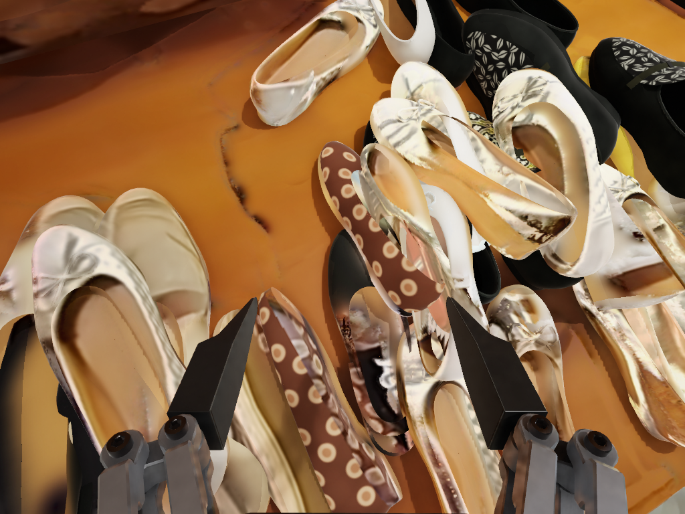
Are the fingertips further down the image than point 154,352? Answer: no
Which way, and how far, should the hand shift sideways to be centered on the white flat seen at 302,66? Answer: left 2.1 in
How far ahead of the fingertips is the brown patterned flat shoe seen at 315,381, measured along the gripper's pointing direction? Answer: ~2.9 in
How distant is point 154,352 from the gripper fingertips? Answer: ~6.4 in
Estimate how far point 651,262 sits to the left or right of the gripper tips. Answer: right 10.7 in
